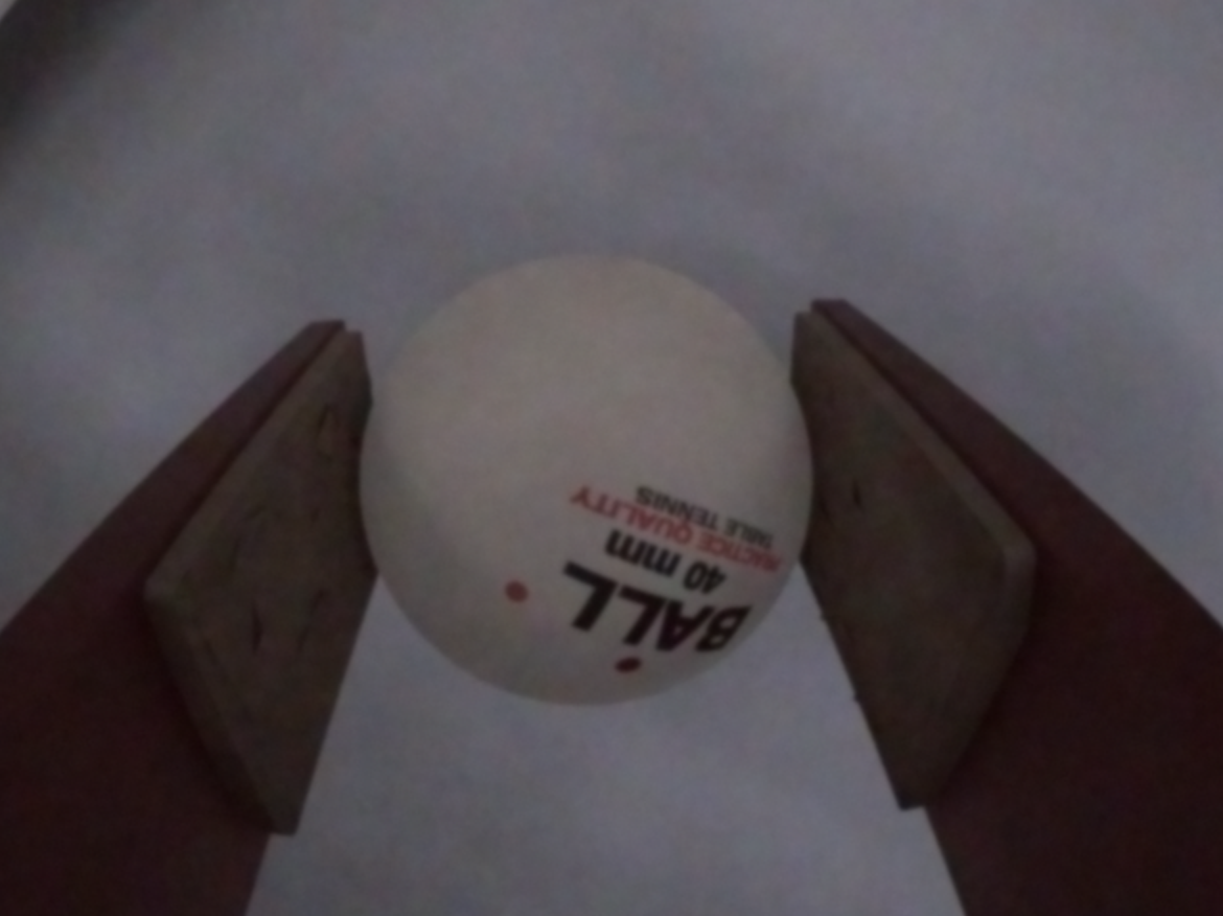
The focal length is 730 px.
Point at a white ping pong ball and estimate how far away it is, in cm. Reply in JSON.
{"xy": [554, 487], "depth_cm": 4.5}
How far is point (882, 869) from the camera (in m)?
0.126
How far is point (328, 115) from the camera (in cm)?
13.0
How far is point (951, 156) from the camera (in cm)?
12.6
